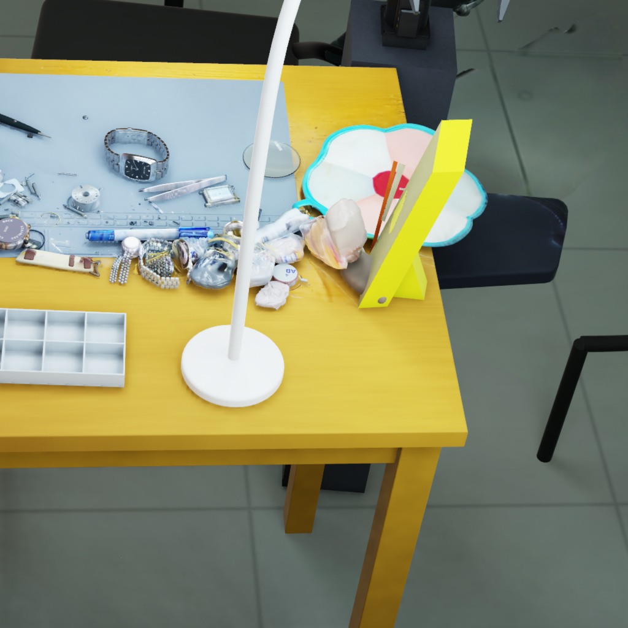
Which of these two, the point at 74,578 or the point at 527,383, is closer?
the point at 74,578

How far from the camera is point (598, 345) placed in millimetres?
2767

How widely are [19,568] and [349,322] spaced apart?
102.3cm

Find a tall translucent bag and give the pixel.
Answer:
(343, 222)

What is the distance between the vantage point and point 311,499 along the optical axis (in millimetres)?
2741

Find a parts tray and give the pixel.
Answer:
(40, 346)

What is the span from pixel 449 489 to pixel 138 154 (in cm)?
108.3

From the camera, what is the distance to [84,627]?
2.631 m

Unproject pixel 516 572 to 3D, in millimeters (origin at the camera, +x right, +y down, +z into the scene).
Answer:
(333, 425, 2801)

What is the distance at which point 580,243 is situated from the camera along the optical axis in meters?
3.382

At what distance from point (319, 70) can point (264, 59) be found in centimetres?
81.8

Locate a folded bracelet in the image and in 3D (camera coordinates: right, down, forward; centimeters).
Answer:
[169,264], at (-16.2, -5.5, 191.2)

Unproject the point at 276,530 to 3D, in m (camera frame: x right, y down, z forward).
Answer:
(-0.061, 0.357, 2.803)

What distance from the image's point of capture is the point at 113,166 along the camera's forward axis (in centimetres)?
201.3

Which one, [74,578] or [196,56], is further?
[196,56]

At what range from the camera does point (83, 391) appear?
1779 millimetres

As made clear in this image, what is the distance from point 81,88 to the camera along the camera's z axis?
2.123m

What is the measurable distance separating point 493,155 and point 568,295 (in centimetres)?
41.4

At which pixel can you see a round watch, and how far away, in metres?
[20,233], 1.908 metres

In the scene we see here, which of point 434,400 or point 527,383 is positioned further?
point 527,383

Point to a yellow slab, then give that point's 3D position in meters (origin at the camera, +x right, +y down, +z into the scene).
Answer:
[430, 185], at (0.120, -0.133, 1.764)

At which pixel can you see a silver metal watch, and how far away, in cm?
[149, 166], 199.6 cm

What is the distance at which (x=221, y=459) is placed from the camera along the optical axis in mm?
1850
